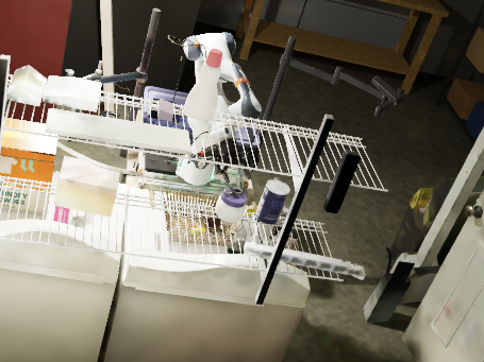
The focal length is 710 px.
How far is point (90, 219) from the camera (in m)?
2.716
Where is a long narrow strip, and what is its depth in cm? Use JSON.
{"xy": [305, 259], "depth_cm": 233.9}
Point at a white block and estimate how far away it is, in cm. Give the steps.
Location: (62, 86)
Endpoints: (45, 87), (98, 97)
Apparent size = sqrt((98 - 45)**2 + (97 - 87)**2) = 54 px
Physical size ~ 15.3 cm
Distance from the camera = focal length * physical size / apparent size = 710 * 15.3 / 54 = 201.2 cm
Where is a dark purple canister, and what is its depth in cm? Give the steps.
Location: (271, 214)
Endpoints: (264, 223), (280, 180)
Apparent size = sqrt((280 - 264)**2 + (223 - 180)**2) = 46 px
Physical size ~ 16.2 cm
Distance from the camera = focal length * physical size / apparent size = 710 * 16.2 / 46 = 250.0 cm
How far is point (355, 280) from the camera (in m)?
4.370
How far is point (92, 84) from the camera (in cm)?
211.0
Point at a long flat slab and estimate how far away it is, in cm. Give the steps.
Location: (99, 132)
Endpoints: (46, 120), (190, 143)
Apparent size = sqrt((190 - 46)**2 + (143 - 120)**2) = 146 px
Physical size ~ 39.7 cm
Distance from the camera = focal length * physical size / apparent size = 710 * 39.7 / 146 = 193.1 cm
